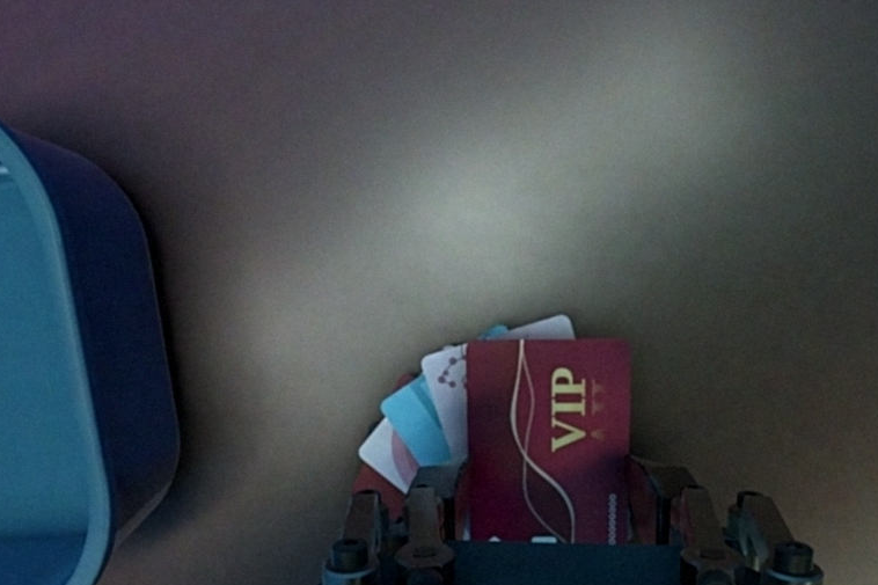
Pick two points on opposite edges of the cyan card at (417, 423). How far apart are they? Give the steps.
Physical size ≈ 1.6 cm
Edge pixels: (396, 431), (438, 416)
Apparent size = √((438 − 396)² + (431 − 416)²) = 45 px
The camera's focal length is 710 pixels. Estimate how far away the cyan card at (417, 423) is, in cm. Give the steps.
Distance = focal length × physical size ÷ apparent size = 710 × 1.6 ÷ 45 = 25.2 cm
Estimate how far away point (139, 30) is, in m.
0.246
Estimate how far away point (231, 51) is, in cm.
24.5
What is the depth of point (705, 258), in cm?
25.0
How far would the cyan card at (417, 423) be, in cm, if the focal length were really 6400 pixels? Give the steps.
Distance = focal length × physical size ÷ apparent size = 6400 × 1.6 ÷ 45 = 227.6 cm
